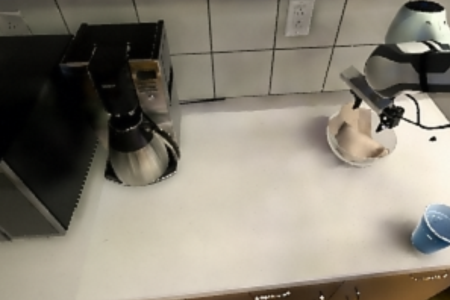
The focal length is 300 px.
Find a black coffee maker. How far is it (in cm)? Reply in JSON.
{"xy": [138, 50], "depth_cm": 70.7}
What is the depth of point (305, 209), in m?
0.814
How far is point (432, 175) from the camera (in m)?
0.895
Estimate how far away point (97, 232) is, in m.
0.765
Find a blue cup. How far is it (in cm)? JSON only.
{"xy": [435, 220], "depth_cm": 73.4}
